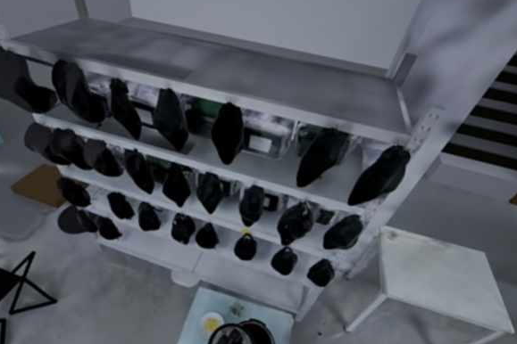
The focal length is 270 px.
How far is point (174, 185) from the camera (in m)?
1.502
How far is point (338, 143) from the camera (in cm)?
110.3
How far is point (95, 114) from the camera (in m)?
1.415
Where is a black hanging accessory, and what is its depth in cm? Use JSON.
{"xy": [382, 176], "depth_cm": 105.5}
